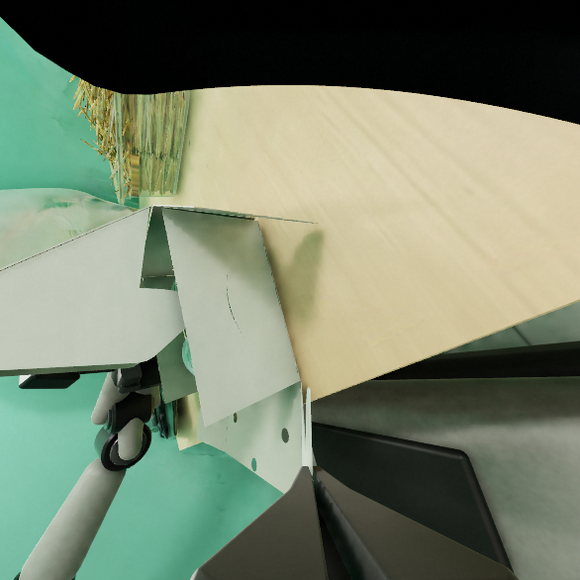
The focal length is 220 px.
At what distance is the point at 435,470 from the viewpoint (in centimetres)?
18.7

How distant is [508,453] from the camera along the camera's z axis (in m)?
0.157

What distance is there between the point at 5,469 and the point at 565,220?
0.847 m

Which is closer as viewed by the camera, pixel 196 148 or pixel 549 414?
pixel 549 414

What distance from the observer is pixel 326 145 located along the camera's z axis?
0.400 ft

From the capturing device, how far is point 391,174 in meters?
0.097

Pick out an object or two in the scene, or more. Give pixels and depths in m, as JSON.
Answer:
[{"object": "pale grey cardboard box", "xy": [95, 323], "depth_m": 0.100}]

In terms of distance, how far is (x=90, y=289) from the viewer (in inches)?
4.00

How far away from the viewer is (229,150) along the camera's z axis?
203 mm

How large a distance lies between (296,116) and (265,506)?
85.8cm

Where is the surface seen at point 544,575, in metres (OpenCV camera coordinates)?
(0.173, 0.195, 0.147)

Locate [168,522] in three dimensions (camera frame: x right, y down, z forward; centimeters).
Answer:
(-28.5, 54.6, 50.0)

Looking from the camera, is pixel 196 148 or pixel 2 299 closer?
pixel 2 299

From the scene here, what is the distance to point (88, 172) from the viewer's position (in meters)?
0.508

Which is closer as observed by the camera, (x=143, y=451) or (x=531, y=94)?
(x=531, y=94)

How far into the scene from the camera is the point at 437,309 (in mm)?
88

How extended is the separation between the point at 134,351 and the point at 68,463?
0.665 m
